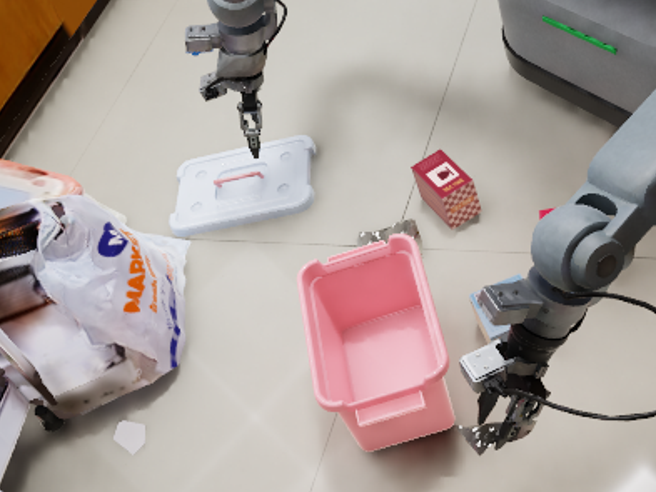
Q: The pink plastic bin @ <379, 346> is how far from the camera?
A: About 155 centimeters
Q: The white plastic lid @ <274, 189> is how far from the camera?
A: About 184 centimeters
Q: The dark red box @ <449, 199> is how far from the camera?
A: About 162 centimeters
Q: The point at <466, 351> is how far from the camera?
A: About 150 centimeters
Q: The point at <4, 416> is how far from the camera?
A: About 151 centimeters
